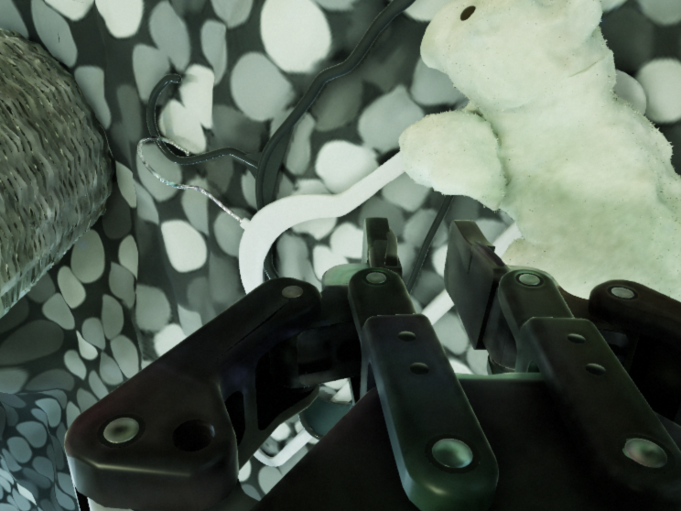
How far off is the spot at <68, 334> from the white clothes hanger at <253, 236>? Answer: ~348mm
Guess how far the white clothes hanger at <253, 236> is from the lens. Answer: ~418mm
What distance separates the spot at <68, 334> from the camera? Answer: ~650mm
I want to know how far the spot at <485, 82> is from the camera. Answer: ~244mm
